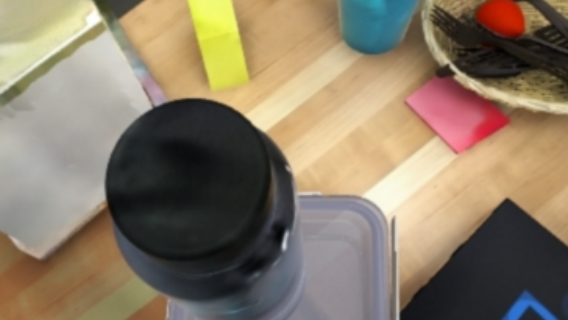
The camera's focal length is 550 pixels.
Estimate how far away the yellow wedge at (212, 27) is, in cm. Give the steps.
Physical size ≈ 3.8 cm
Opposite edges: (196, 32), (236, 22)
Size in pixels = √((236 - 196)² + (32 - 22)²) = 41 px
Distance from the camera = focal length · physical size / size in pixels = 550 · 3.8 / 41 = 51.0 cm
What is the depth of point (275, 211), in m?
0.234
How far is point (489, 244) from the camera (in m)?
0.407
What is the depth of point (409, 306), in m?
0.403
